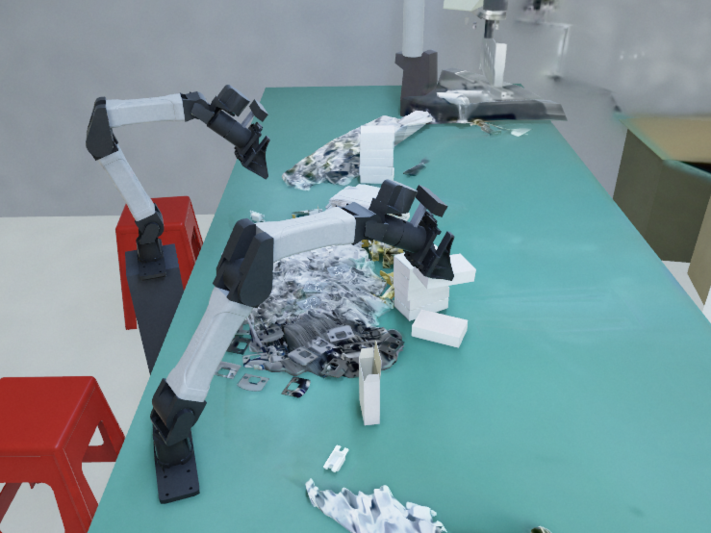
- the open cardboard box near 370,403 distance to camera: 1.22 m.
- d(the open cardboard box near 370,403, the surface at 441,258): 0.32 m.
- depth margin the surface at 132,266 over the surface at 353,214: 0.58 m.
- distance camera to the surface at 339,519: 1.07 m.
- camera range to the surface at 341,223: 1.16 m.
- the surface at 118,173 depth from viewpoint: 1.63 m.
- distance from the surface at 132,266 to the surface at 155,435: 0.75 m.
